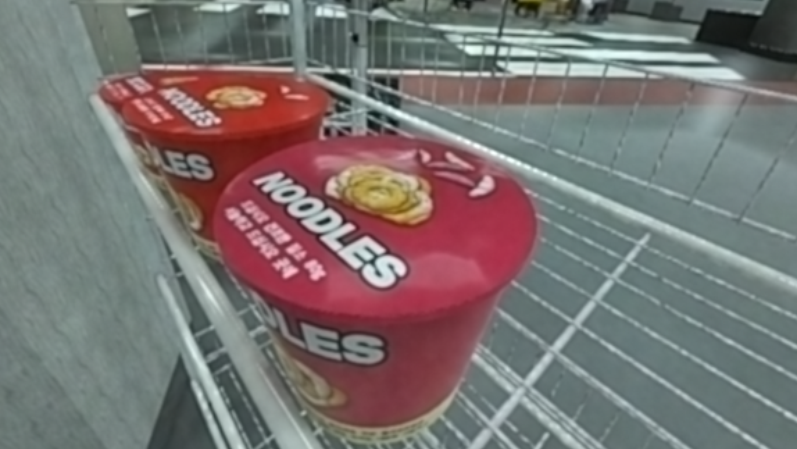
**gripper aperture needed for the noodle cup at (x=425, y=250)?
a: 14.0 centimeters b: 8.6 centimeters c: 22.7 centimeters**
b: 8.6 centimeters

